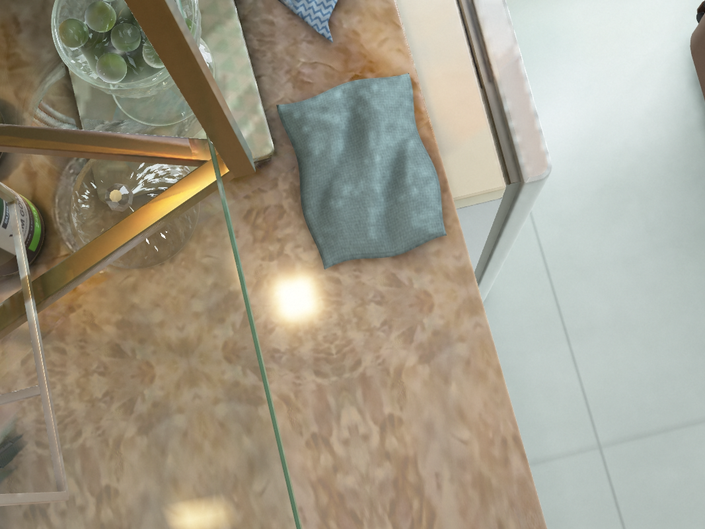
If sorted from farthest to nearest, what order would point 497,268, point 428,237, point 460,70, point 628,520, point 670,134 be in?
point 670,134 > point 628,520 > point 497,268 > point 460,70 > point 428,237

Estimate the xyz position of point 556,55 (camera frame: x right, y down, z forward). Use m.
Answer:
(0.359, -0.367, 1.743)

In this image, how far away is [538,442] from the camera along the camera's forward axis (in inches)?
63.83

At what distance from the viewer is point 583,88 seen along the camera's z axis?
1.729 metres

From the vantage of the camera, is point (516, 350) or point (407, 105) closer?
point (407, 105)

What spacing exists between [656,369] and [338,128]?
1.010m

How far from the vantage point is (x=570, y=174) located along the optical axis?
170.2cm

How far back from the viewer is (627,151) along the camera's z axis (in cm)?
170.4

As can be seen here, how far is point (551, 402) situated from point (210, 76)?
1.365 metres

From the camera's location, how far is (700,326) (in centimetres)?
164.2

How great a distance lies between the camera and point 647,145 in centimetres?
170.4

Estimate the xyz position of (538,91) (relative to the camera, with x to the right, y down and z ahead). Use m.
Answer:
(0.326, -0.303, 1.732)

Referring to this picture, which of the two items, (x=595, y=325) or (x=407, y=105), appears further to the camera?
(x=595, y=325)

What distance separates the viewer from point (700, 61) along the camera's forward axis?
5.373 ft

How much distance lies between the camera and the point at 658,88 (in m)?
1.721

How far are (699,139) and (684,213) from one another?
0.440ft

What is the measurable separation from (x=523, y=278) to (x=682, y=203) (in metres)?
0.298
